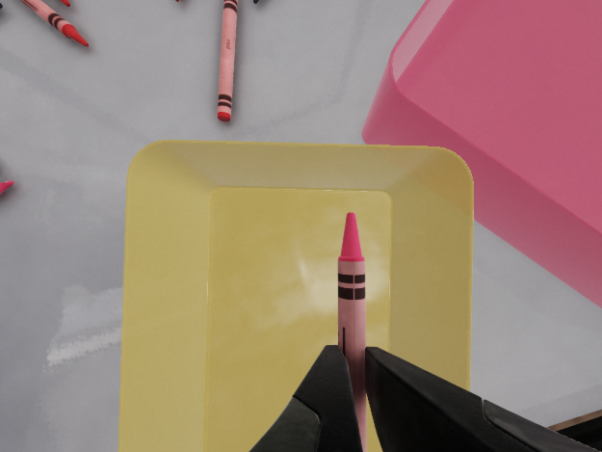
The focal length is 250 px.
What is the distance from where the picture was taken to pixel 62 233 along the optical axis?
0.16 metres

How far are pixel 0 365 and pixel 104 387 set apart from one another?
0.224ft

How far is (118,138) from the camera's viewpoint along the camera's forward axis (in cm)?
16.1

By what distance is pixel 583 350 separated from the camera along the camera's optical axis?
0.16m

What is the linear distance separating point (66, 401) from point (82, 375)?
1.9 centimetres

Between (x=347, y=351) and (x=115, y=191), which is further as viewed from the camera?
(x=115, y=191)

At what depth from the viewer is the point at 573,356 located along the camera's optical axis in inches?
6.27

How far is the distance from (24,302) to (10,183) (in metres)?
0.08

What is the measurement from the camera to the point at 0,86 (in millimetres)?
162

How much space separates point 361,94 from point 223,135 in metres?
0.09

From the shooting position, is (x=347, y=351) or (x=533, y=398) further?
(x=533, y=398)

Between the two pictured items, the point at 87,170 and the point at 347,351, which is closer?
the point at 347,351

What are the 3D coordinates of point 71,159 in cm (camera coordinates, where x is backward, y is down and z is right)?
(-16.1, -4.3, -14.8)

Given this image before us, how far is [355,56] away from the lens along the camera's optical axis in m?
0.16

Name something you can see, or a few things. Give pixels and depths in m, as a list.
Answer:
- red crayon (56, 21): 0.154 m

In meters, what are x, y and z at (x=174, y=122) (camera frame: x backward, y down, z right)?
(-0.161, -0.067, -0.082)

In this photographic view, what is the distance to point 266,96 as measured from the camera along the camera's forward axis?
0.527 feet

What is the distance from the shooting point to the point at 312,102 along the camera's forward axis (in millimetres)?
161
